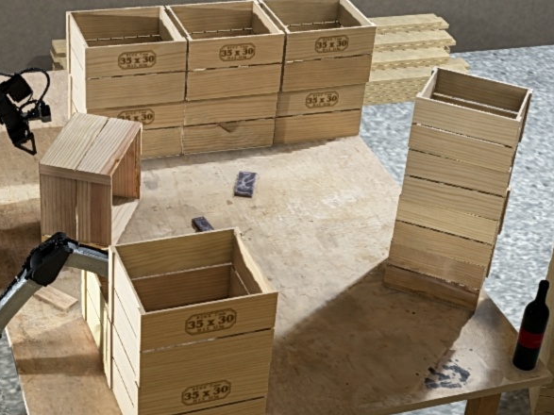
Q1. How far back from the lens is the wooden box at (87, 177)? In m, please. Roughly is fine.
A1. 3.7 m

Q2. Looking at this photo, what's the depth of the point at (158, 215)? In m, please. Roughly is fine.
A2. 4.0 m

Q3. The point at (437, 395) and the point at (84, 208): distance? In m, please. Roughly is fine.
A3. 1.2 m

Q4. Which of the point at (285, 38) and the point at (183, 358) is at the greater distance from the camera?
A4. the point at (285, 38)

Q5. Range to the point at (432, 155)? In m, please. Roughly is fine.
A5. 3.5 m

